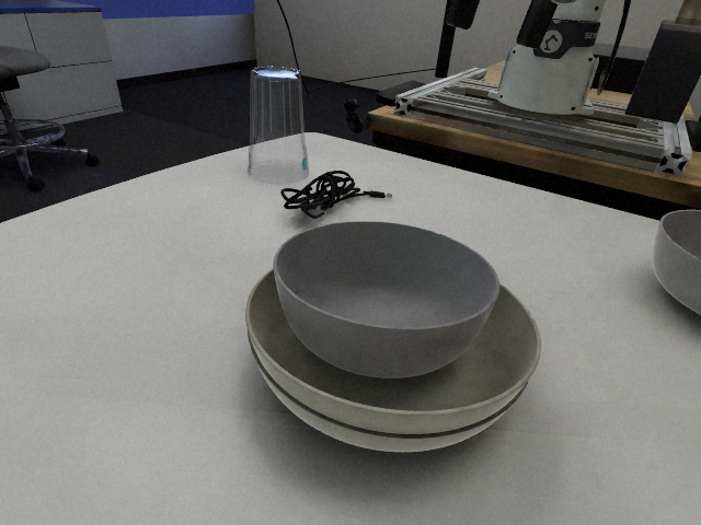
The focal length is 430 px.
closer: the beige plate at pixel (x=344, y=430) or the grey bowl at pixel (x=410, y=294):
the beige plate
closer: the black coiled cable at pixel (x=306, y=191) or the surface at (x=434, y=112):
the black coiled cable at pixel (x=306, y=191)
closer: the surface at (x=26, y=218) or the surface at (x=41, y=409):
the surface at (x=41, y=409)
